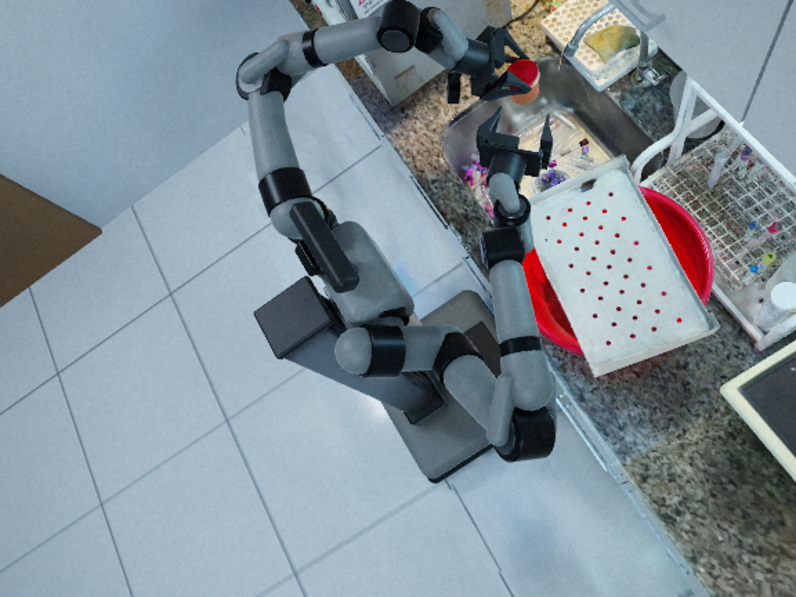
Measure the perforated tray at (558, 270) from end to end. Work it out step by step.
Actual size ≈ 36.5 cm
Edges: (574, 177), (658, 355)
Size in pixels = √((658 - 574)² + (355 - 177)²) = 197 px
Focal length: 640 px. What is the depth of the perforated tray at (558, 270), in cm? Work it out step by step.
Distance from the camera = focal length × actual size / size in pixels = 640 × 36.5 / 197 = 118.6 cm
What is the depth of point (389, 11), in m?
1.03
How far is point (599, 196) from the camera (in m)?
1.21
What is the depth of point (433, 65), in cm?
149.4
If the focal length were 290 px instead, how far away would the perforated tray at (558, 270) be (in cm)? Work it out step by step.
Distance from the camera = focal length × actual size / size in pixels = 290 × 36.5 / 197 = 53.7 cm
